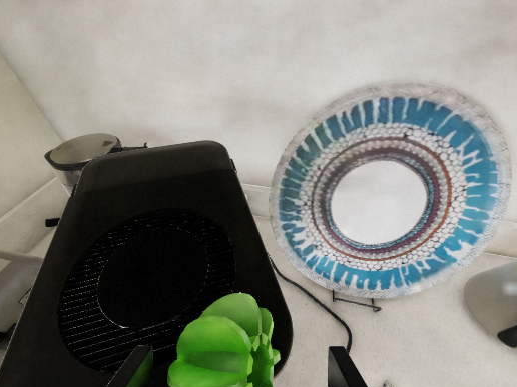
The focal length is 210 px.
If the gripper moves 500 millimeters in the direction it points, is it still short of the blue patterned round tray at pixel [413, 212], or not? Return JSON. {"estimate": false}
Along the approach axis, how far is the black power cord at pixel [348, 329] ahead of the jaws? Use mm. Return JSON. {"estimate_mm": 295}
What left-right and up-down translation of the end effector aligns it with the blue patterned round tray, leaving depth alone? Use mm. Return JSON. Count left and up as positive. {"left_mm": -320, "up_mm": 38}
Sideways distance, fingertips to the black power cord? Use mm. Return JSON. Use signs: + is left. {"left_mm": -191}
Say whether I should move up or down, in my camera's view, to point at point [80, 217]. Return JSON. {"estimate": "up"}
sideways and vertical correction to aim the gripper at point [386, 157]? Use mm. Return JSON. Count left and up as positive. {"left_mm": -254, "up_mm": 143}
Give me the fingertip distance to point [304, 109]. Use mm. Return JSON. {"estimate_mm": 411}
